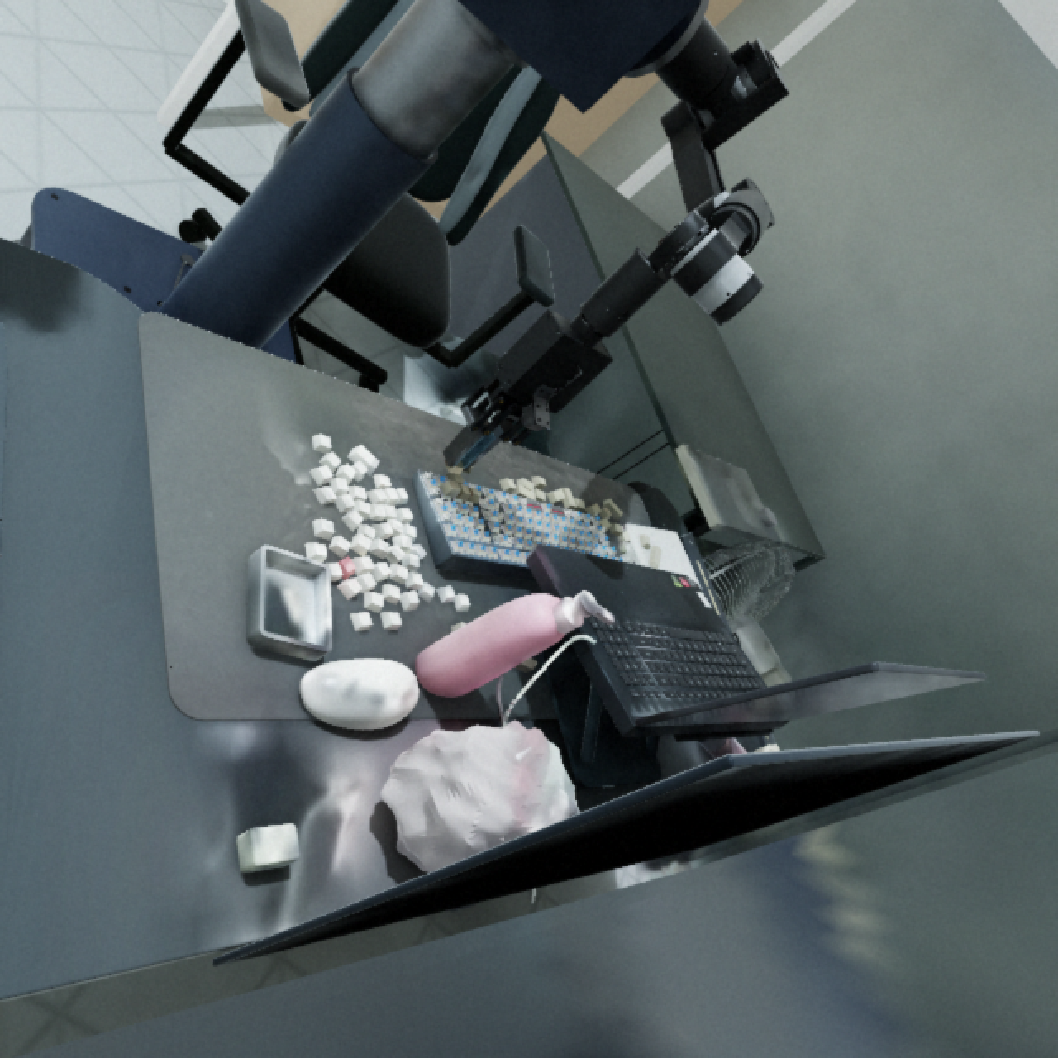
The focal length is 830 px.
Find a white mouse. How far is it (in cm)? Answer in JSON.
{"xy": [372, 693], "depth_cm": 74.8}
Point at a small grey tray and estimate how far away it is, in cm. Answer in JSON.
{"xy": [296, 630], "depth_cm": 75.9}
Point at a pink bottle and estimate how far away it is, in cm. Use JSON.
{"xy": [481, 655], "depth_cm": 78.8}
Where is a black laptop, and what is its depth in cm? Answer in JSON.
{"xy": [680, 671], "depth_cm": 96.8}
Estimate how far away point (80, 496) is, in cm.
67.1
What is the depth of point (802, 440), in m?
2.279
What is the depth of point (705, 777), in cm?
37.0
